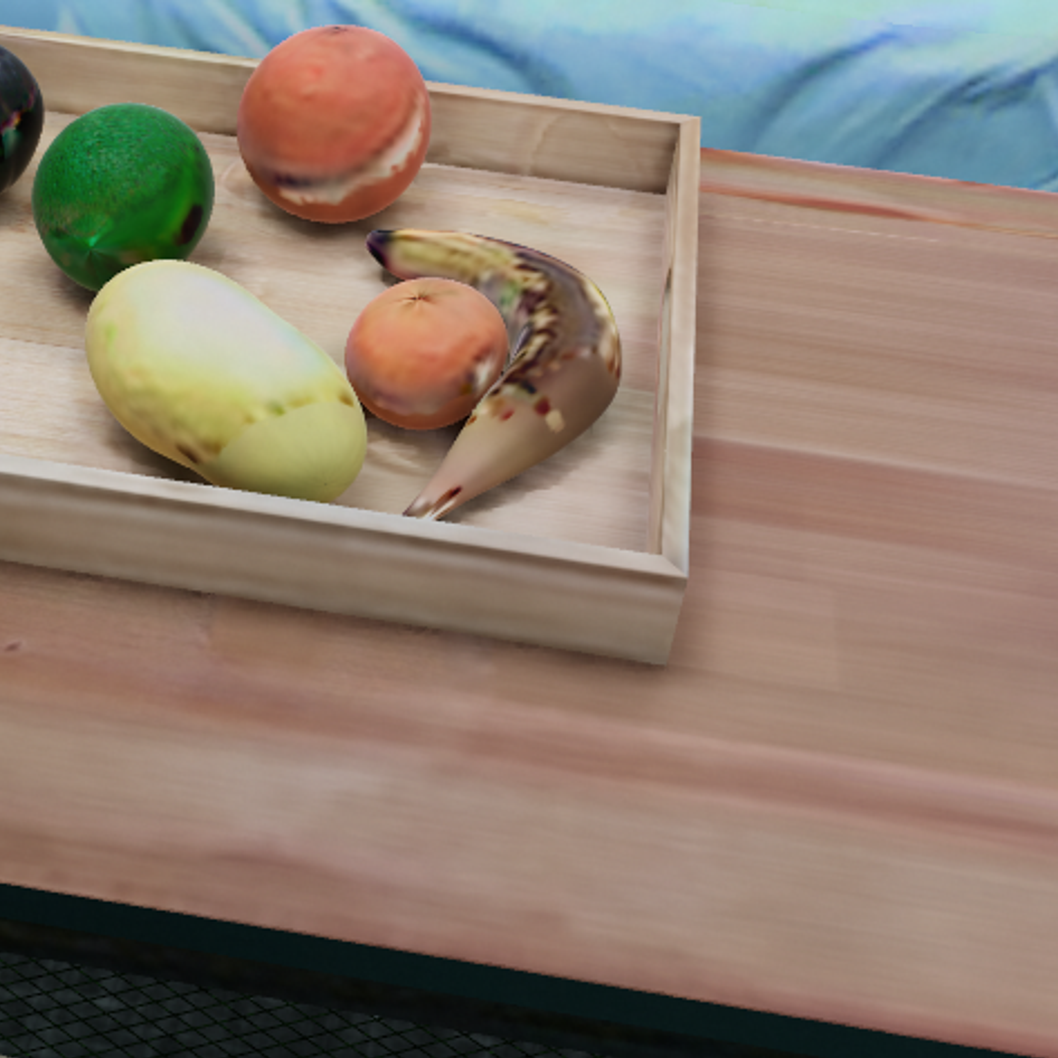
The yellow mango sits 533 millimetres from the camera.
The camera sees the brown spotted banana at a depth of 570 millimetres.
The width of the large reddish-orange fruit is 74 millimetres.
